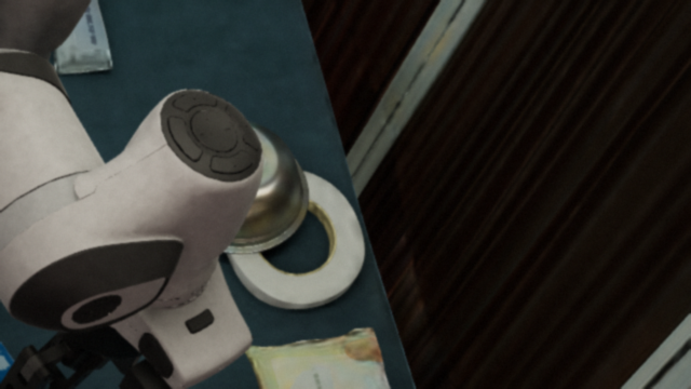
1. Camera-to-white ring at (258, 276) range?
roughly 1.92m
2. Give an estimate of the distance between point (465, 317) and the white ring at (258, 276).
roughly 0.20m
3. Distance of point (593, 45) from the lens?
roughly 1.77m
4. what is distance of point (105, 5) to the camera
roughly 2.03m
5. hey which is further back, point (15, 376) or point (465, 317)
point (465, 317)
6. From this vantage point, how far off is point (574, 91)?
roughly 1.80m
